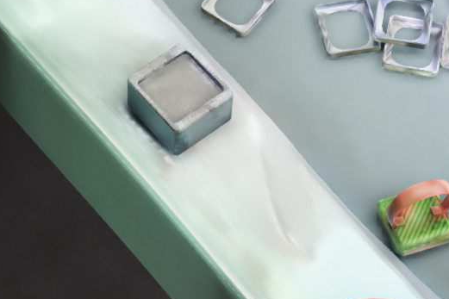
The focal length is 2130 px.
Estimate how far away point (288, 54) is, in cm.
155.5
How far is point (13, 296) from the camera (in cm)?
226.1
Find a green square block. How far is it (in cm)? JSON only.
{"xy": [412, 212], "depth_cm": 147.0}
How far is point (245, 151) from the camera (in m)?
1.506
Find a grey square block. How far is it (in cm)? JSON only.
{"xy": [194, 102], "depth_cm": 149.5}
